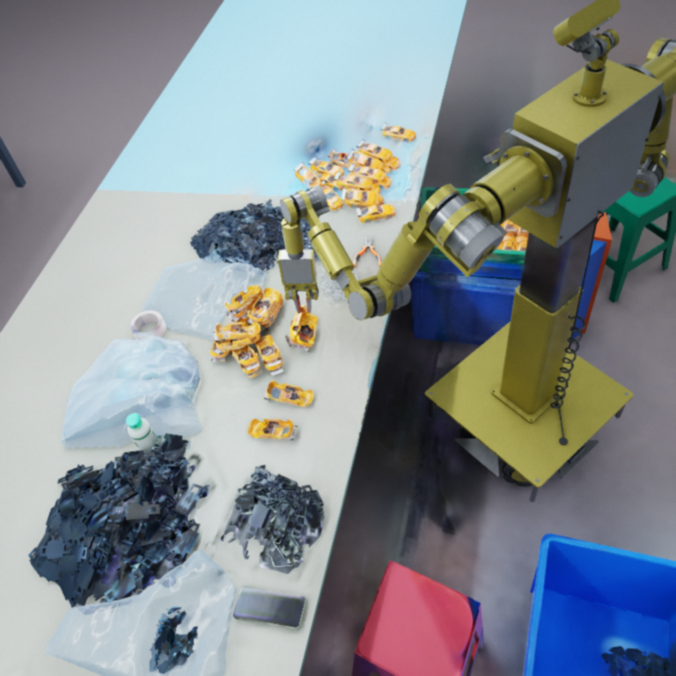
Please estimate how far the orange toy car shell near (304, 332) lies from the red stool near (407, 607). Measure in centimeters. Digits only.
83
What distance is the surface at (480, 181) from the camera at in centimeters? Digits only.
144
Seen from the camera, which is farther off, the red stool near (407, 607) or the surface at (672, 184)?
surface at (672, 184)
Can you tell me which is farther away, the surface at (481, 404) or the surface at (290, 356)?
surface at (481, 404)
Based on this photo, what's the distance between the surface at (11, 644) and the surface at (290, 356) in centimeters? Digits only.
101
